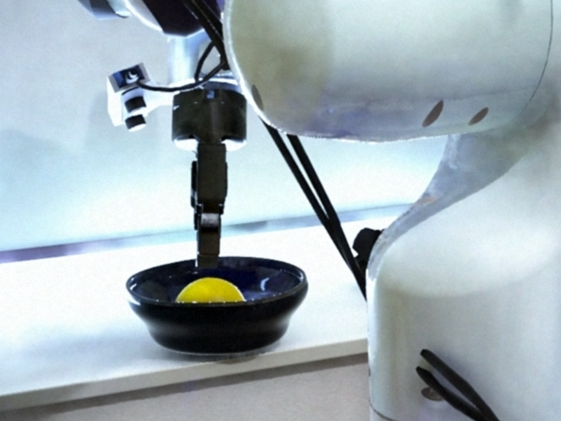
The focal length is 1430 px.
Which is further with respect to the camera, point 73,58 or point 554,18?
point 73,58

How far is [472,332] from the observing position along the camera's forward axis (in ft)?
2.166

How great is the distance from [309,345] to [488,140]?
74.4 cm

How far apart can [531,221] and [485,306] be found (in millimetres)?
46

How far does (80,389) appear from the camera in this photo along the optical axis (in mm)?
1334

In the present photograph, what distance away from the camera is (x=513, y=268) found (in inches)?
25.84

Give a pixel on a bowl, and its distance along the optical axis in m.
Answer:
[188, 324], 1.350 m

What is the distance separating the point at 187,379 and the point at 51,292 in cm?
38.4

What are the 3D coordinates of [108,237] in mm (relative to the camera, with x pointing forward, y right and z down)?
(1725, -208, 32)

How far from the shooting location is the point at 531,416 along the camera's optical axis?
67.0 cm

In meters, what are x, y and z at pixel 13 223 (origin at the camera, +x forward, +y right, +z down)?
(1.675, -0.315, 0.015)

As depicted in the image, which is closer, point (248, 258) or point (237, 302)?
point (237, 302)

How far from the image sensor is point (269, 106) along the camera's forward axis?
2.068 feet

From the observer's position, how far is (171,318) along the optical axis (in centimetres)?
135.1

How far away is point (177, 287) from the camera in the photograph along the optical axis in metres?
1.501

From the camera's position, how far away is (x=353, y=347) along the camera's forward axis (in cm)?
144.4

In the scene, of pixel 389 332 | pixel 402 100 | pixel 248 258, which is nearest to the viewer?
pixel 402 100

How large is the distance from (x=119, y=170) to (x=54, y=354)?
348 mm
